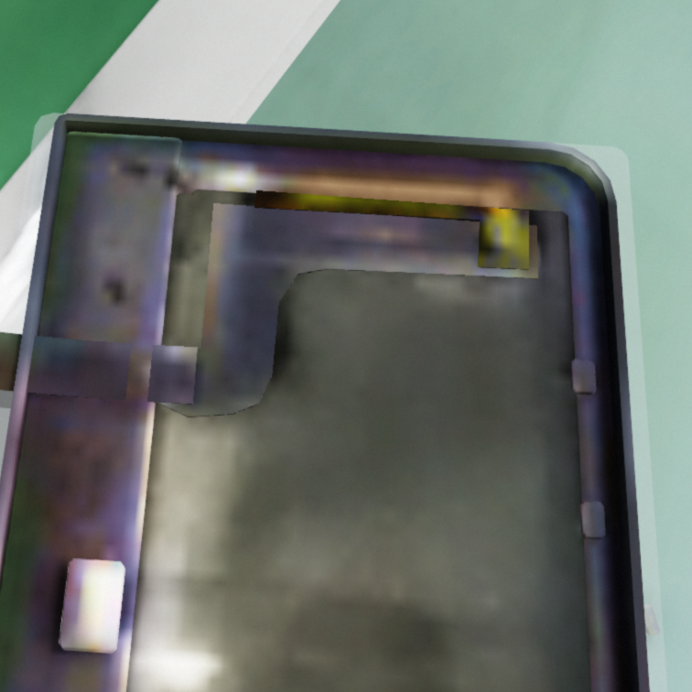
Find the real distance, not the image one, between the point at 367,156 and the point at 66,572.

The point at 367,156 and the point at 66,572 sit about 8.2cm from each other.

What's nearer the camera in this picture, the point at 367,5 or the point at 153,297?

Comparing how far the point at 367,5 and the point at 153,297 are from the camera, the nearer is the point at 153,297.

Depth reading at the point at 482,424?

Relative to the camera, the point at 482,424 sits at a depth of 18.4cm.

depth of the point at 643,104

The camera sees the point at 643,104 at a depth of 38.8cm.

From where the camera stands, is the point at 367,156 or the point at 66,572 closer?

Weighing the point at 367,156 against the point at 66,572 for camera distance, the nearer is the point at 66,572.

